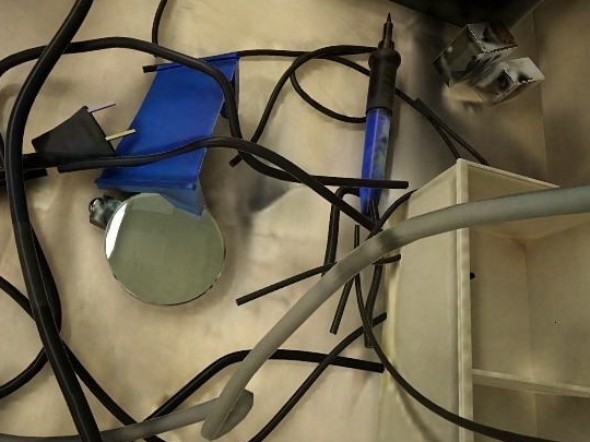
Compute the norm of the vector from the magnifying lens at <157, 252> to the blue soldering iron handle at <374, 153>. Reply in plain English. distance from the magnifying lens at <157, 252> to the blue soldering iron handle at <374, 153> is roughly 145 millimeters
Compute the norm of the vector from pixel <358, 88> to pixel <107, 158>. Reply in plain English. distance from pixel <358, 88> to pixel <107, 158> is roughly 178 millimeters
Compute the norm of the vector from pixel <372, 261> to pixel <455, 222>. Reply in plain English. distance from pixel <372, 261> to pixel <455, 222> is roughly 27 millimeters
